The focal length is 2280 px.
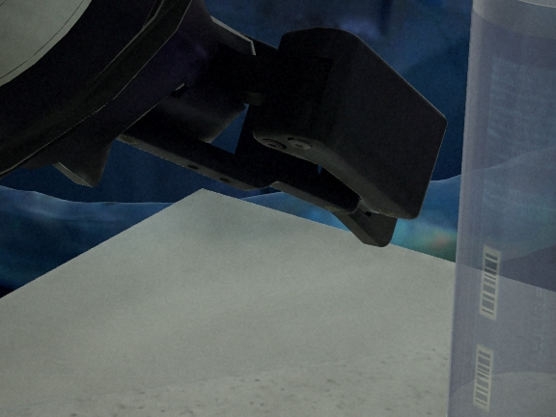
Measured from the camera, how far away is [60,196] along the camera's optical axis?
64.99 inches

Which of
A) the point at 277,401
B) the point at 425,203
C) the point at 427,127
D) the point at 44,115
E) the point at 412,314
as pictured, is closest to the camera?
the point at 44,115

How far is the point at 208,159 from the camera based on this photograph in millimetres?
554

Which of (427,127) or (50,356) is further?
(50,356)

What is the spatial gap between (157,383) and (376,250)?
0.557 ft

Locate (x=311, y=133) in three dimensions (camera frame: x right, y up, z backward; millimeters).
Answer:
(8, 17, -515)

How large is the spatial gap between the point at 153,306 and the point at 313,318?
2.81 inches

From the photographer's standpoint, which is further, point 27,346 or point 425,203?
point 425,203

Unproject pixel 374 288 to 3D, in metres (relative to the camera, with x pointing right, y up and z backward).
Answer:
(0.044, -0.036, -1.042)

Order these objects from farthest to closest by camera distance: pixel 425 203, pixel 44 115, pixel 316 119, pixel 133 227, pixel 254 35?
pixel 254 35
pixel 425 203
pixel 133 227
pixel 316 119
pixel 44 115

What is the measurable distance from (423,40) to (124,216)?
478 mm

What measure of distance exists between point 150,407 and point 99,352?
0.175 feet

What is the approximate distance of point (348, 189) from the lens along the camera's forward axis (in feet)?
1.872

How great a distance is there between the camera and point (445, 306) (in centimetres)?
102.7

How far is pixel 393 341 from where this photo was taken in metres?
0.994

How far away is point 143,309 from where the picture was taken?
39.98 inches

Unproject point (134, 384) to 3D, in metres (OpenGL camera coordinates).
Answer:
(-0.060, -0.073, -0.950)

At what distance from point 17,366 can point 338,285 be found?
16.3 cm

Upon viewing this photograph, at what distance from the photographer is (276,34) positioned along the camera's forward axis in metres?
1.657

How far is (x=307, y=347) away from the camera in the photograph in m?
0.986

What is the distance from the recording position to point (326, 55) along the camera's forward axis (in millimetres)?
519

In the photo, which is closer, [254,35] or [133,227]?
[133,227]

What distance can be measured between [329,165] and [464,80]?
3.509 feet
